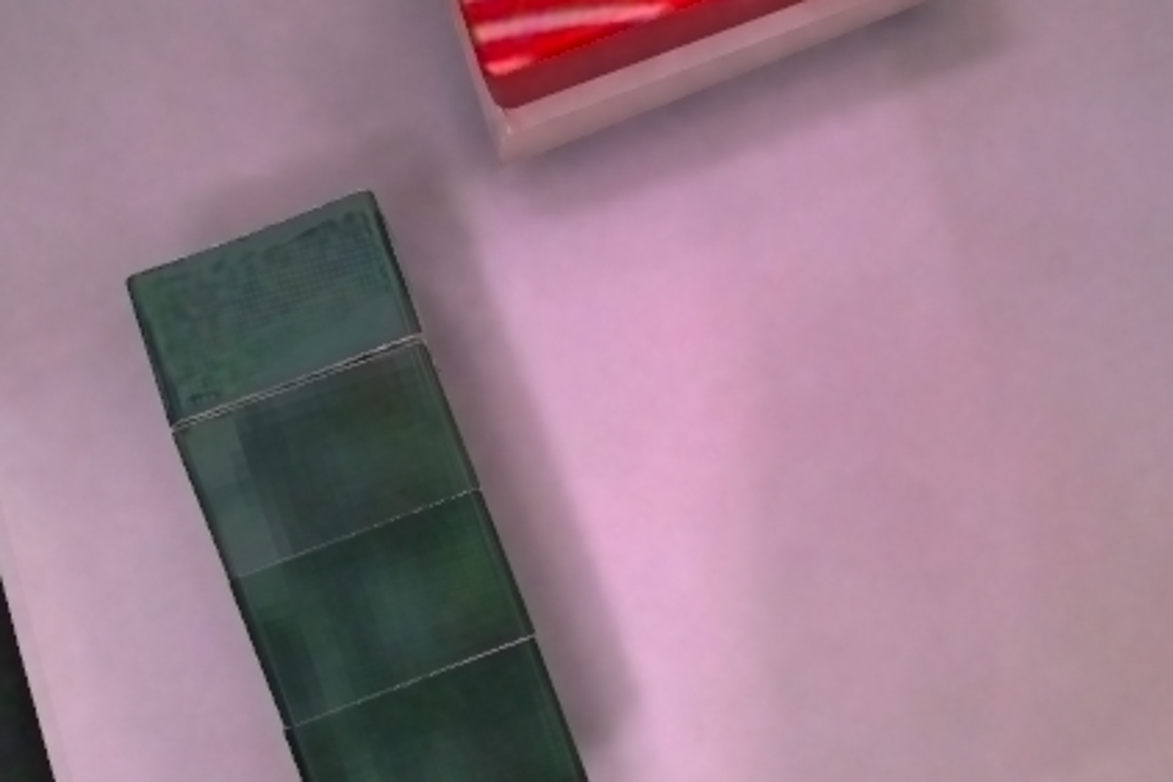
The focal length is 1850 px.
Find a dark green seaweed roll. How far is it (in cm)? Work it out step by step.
Location: (350, 264)
Edges: (150, 358), (410, 278)
Size in pixels = √((410 - 150)² + (358 - 278)²) = 272 px
Physical size ≈ 3.7 cm
Distance from the camera = focal length · physical size / size in pixels = 1850 · 3.7 / 272 = 25.2 cm
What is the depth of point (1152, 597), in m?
0.301
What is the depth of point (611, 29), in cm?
26.3
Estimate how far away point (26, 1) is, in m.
0.289
